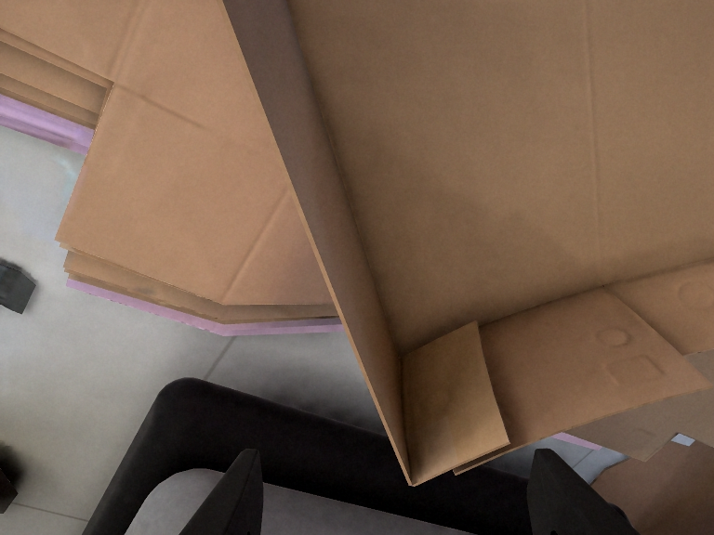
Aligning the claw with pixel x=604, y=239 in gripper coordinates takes 5.9 inches to the right and 3.4 inches down.
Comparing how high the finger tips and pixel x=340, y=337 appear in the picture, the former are lower.
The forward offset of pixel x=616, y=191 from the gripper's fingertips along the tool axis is 10.2 inches.
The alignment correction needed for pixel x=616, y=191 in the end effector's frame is 5.9 inches to the right and 2.1 inches down.
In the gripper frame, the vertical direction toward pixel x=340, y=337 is down.
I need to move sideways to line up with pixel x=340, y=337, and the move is 0.9 inches to the left.
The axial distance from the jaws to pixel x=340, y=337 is 12.9 inches.
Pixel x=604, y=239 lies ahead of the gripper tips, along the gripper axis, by 10.3 inches.
